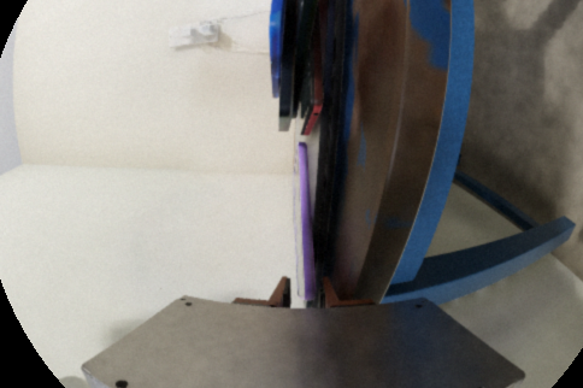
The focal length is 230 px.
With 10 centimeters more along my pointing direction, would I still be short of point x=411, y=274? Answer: no
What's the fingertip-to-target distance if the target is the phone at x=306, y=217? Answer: 7 centimeters
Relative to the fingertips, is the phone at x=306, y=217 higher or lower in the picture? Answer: higher
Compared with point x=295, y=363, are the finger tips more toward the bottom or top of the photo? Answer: top
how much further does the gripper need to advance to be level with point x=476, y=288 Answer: 9 centimeters
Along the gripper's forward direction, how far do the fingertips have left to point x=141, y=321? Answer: 8 centimeters
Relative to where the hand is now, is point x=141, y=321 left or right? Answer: left
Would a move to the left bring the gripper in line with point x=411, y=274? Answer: no
